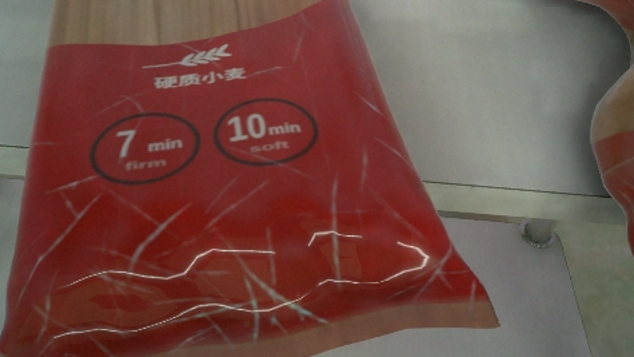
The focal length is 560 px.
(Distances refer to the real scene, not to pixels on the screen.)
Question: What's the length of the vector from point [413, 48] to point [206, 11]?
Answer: 7.7 cm

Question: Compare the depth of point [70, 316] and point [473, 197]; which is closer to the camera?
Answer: point [70, 316]

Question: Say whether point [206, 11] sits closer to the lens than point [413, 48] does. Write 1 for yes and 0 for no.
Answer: 1

